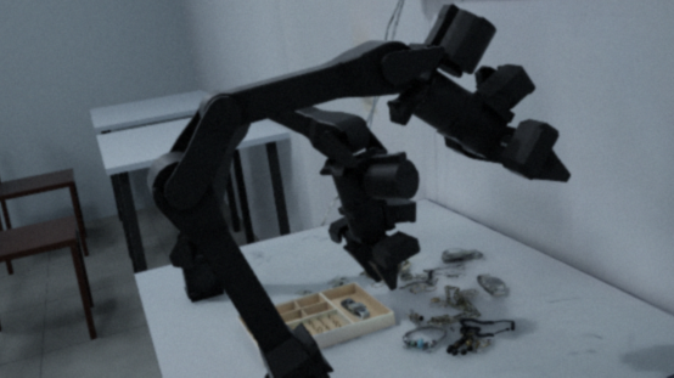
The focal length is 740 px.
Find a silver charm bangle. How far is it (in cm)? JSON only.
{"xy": [405, 340], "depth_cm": 111.0}
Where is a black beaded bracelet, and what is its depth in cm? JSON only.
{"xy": [454, 348], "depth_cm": 107.7}
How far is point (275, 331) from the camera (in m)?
0.792
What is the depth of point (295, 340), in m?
0.799
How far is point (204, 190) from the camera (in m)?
0.721
